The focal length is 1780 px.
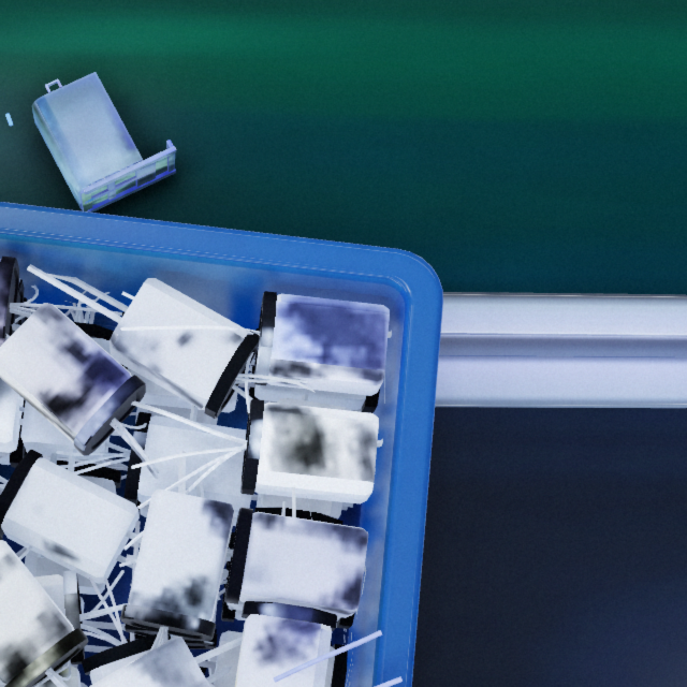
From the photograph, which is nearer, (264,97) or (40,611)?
(40,611)

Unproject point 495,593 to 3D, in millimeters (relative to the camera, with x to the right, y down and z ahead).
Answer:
(54, 89, 638)

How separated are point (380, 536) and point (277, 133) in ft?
0.594

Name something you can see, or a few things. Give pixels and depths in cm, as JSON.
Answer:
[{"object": "electrical component", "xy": [355, 333], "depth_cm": 57.9}, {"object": "pale plastic housing", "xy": [77, 129], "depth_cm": 64.1}]

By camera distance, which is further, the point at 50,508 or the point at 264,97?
the point at 264,97

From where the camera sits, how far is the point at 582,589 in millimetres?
641

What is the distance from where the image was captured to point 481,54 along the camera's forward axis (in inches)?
27.33

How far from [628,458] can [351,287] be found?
0.138 meters

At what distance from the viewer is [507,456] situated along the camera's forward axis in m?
0.651

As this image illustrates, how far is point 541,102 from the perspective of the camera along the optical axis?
2.269ft

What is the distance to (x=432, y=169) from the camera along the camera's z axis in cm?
68.0

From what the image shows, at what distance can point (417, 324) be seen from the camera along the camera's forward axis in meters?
0.574

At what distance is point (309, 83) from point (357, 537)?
202 mm

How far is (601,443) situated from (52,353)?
0.689ft

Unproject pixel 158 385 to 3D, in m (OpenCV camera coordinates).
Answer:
(-0.062, 0.014, 0.594)

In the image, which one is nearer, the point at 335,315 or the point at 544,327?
the point at 335,315

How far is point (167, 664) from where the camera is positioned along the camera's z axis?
547 millimetres

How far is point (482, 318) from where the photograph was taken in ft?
2.172
